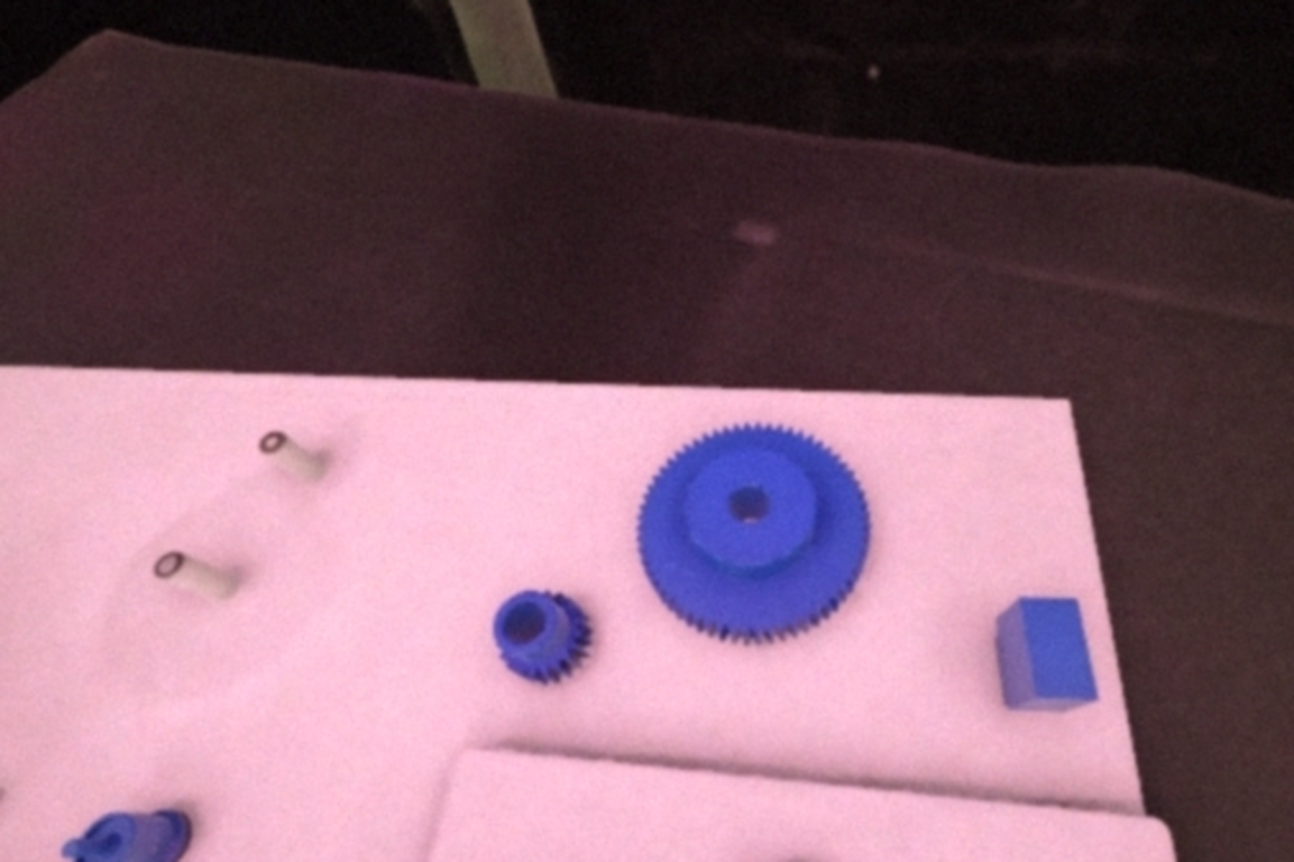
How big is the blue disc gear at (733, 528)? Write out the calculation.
True span ≈ 6.1 cm
Edges: (639, 505), (863, 561)
Span in pixels = √((863 − 639)² + (561 − 505)²) = 231 px
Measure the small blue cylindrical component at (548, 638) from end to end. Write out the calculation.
True span ≈ 2.3 cm
Edges: (494, 638), (590, 638)
Span in pixels = 590 − 494 = 96 px
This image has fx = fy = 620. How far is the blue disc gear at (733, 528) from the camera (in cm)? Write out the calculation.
Distance = focal length × true span / span in pixels = 620 × 6.1 / 231 = 16.4 cm
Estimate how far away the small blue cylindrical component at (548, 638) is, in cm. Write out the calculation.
Distance = focal length × true span / span in pixels = 620 × 2.3 / 96 = 14.9 cm
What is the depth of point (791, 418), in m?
0.191
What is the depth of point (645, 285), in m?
0.232
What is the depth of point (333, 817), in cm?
14.8
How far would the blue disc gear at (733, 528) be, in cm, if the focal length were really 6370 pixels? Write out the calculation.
Distance = focal length × true span / span in pixels = 6370 × 6.1 / 231 = 168.2 cm
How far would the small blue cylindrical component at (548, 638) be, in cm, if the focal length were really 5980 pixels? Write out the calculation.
Distance = focal length × true span / span in pixels = 5980 × 2.3 / 96 = 143.3 cm
